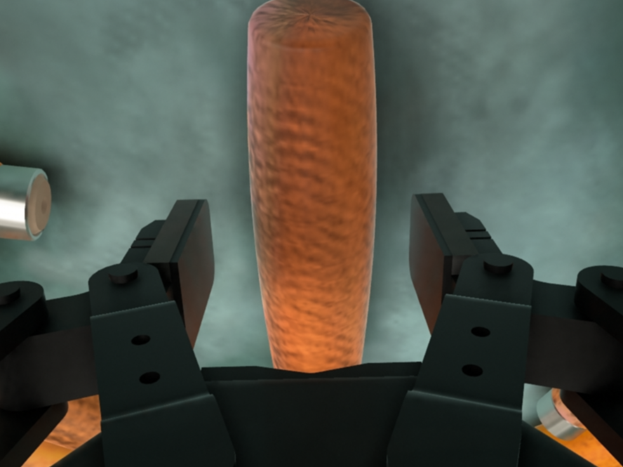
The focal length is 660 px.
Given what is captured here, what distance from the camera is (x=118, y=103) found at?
15.4 cm

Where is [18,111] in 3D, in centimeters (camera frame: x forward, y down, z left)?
(15.5, -2.9, 6.9)

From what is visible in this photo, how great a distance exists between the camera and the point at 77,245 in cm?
18.3

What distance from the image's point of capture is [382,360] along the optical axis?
225 millimetres

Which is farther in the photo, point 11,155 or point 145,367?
point 11,155

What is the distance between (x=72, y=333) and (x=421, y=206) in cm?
7.6

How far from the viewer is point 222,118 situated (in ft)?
0.516

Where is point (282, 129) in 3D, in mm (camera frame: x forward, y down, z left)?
(127, -20, 6)

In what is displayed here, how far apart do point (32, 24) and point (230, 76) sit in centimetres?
4.3

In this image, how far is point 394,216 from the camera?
18.0cm

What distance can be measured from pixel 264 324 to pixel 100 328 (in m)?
0.121

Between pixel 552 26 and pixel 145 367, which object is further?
pixel 552 26

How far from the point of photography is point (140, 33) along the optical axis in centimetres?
14.3

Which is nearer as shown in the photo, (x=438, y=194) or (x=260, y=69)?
(x=260, y=69)

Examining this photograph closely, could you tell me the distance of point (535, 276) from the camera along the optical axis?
20.0 cm

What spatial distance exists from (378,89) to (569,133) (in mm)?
52

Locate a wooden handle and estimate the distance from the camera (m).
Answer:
[315,240], 0.144 m

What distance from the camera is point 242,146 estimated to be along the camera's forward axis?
0.163 metres
